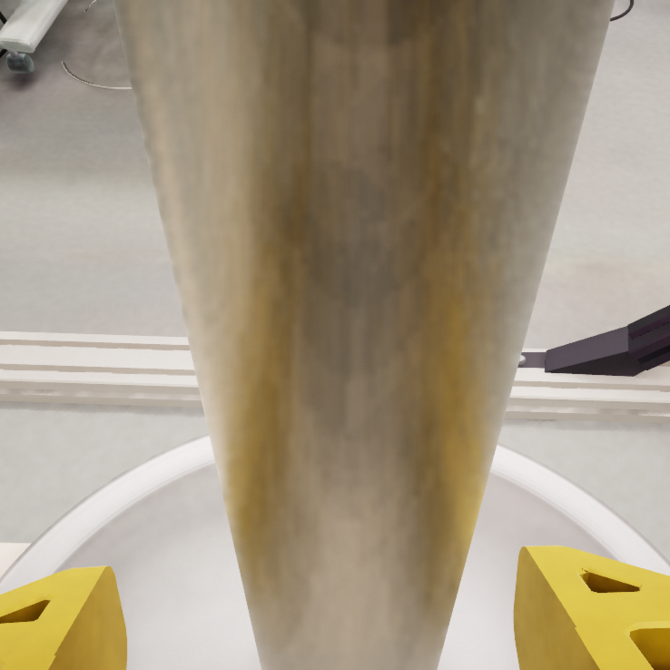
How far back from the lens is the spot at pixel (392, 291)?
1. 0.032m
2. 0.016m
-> 1. 0.032m
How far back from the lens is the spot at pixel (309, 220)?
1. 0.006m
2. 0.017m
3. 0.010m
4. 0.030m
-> 4. 0.030m
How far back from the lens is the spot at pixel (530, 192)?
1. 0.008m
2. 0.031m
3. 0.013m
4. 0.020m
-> 2. 0.031m
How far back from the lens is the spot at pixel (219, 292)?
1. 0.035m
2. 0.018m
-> 1. 0.035m
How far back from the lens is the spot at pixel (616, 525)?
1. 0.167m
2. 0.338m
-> 1. 0.167m
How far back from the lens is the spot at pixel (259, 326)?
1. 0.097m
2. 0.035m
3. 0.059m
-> 2. 0.035m
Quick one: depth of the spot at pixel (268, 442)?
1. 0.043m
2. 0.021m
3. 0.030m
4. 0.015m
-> 1. 0.043m
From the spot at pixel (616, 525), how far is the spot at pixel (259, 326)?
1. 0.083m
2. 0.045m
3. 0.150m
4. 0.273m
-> 3. 0.150m
